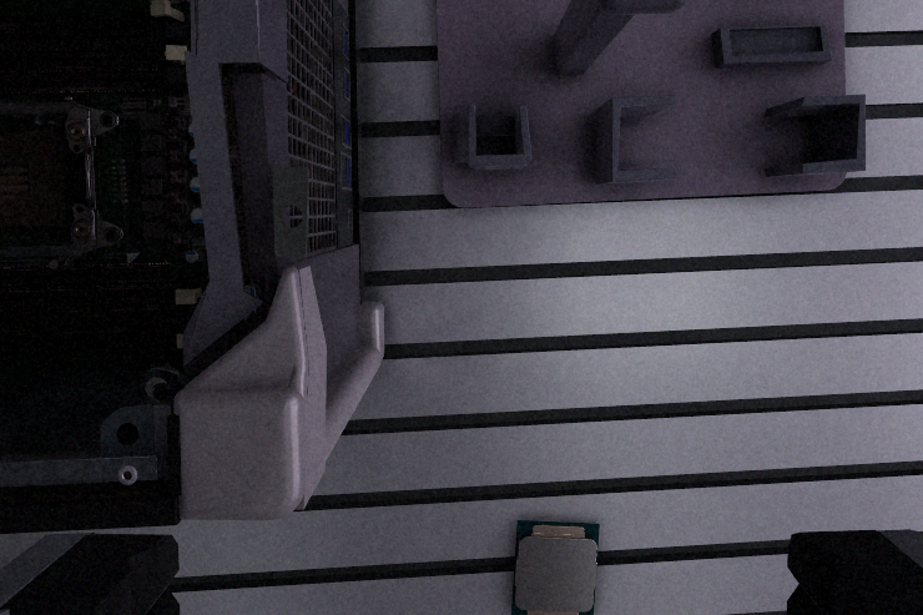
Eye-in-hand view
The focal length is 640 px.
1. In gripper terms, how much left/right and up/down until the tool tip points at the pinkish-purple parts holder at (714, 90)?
Right 12.4 centimetres, then up 10.7 centimetres
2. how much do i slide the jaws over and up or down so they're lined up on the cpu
Right 3.1 centimetres, then down 16.2 centimetres
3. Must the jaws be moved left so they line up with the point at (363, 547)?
Yes
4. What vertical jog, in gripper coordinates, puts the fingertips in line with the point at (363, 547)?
Down 14.1 centimetres
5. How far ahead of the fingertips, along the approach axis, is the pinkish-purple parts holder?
Approximately 26.6 centimetres
